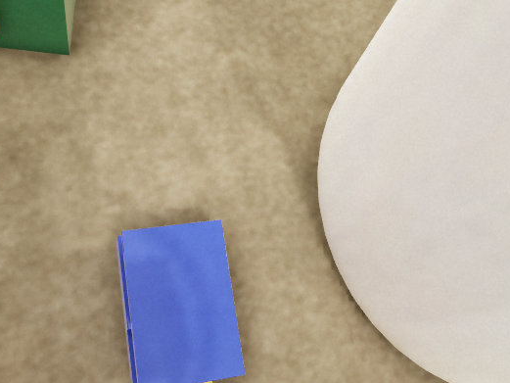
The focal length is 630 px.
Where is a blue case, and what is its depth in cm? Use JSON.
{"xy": [186, 329], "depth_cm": 25.9}
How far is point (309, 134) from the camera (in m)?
0.336
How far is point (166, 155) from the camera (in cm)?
31.3
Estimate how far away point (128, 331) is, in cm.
26.6
